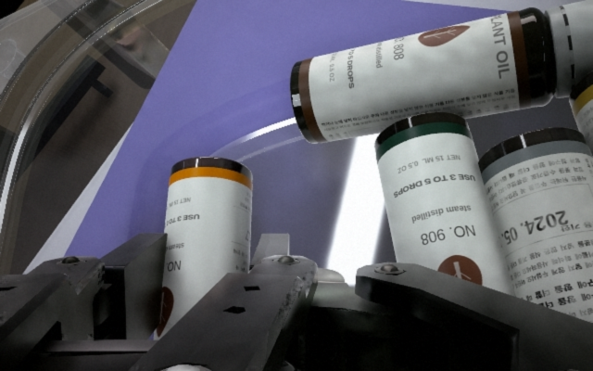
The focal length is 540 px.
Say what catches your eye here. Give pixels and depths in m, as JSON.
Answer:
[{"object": "white bottle", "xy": [425, 69], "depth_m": 0.130}]

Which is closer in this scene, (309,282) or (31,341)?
(31,341)

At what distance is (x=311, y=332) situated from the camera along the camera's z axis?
3.72 inches

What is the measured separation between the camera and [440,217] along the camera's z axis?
0.378ft

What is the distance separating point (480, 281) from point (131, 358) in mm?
71

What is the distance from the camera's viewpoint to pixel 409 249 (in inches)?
4.64

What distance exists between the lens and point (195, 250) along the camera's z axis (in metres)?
0.137

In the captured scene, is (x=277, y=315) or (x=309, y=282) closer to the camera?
(x=277, y=315)

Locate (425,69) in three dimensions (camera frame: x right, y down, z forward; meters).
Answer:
(0.031, -0.028, 0.130)

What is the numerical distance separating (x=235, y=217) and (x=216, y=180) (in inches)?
0.44

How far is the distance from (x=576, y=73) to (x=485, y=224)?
0.041m

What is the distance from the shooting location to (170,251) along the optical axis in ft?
0.459

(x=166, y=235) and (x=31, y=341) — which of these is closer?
(x=31, y=341)

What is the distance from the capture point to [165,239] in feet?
0.464

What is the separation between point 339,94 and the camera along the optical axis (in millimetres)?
138

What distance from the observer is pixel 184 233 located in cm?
13.9

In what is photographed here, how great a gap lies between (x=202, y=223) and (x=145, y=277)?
2.2 centimetres

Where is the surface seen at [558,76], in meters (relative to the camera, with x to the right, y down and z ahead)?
(0.060, -0.025, 0.123)
